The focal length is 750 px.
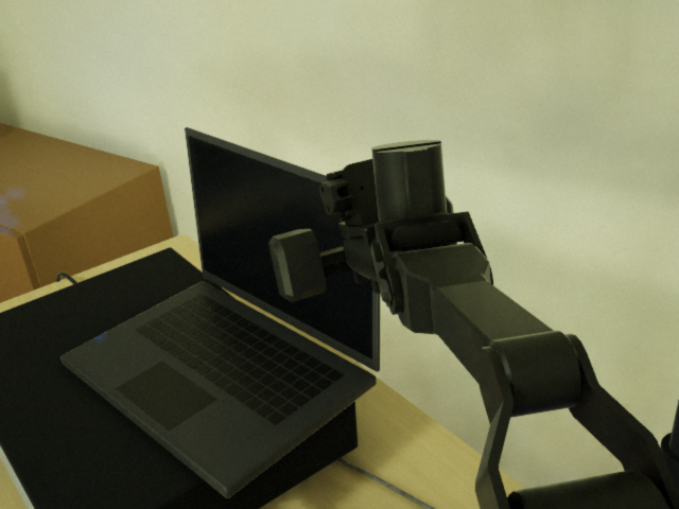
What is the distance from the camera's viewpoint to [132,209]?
2.01m

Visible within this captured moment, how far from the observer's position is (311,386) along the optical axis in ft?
2.86

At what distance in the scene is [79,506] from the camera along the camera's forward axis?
758 mm

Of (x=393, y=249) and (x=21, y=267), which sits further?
(x=21, y=267)

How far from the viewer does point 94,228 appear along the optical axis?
1921 mm

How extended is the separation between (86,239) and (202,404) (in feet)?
3.87

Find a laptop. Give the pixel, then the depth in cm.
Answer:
(248,372), 90.1 cm

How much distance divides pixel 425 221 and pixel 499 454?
26.7cm

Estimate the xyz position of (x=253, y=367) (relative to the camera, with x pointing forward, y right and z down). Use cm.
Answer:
(90.8, -10.5, 13.8)

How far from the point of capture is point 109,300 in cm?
108.5

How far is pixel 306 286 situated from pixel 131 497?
0.29 metres

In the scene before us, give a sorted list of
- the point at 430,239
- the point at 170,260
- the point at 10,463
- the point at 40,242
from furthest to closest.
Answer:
the point at 40,242 > the point at 170,260 > the point at 10,463 > the point at 430,239

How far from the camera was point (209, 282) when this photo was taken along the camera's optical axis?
3.646 ft

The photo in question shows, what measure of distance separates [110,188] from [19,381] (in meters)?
1.08

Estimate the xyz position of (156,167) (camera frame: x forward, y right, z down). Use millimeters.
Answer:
(2043, -502, -240)

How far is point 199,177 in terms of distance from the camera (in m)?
1.00

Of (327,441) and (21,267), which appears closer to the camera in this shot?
(327,441)

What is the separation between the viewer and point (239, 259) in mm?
1002
